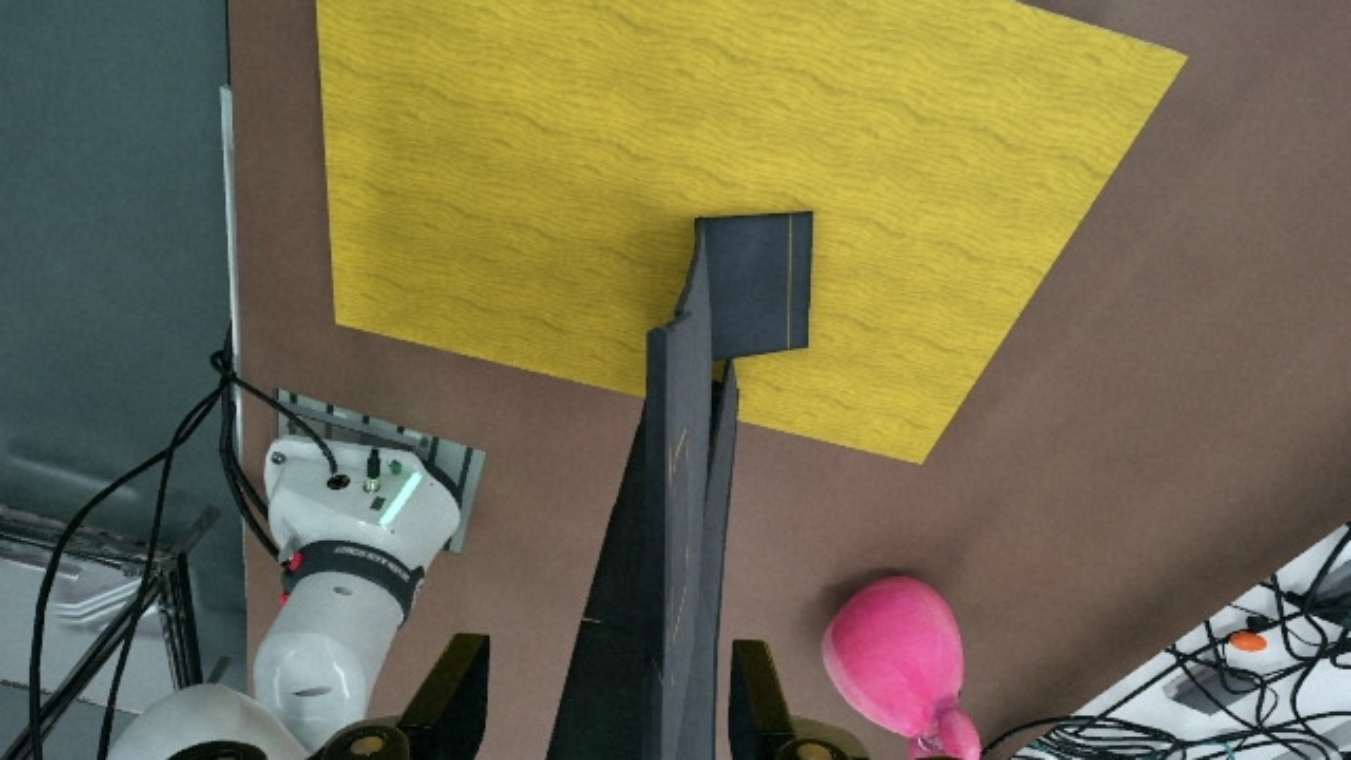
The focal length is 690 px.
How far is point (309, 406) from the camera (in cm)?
77.8
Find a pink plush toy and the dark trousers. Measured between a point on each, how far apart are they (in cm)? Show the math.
Pink plush toy: pixel (906, 670), depth ≈ 79.2 cm
Dark trousers: pixel (649, 649), depth ≈ 14.4 cm
Difference in the image plane ≈ 38.5 cm
Depth difference = 79.2 - 14.4 = 64.8 cm
Straight-line distance = √(difference in the image plane² + depth difference²) = √(38.5² + 64.8²) = 75.4 cm
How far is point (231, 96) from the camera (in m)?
0.581
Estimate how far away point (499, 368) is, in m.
0.723
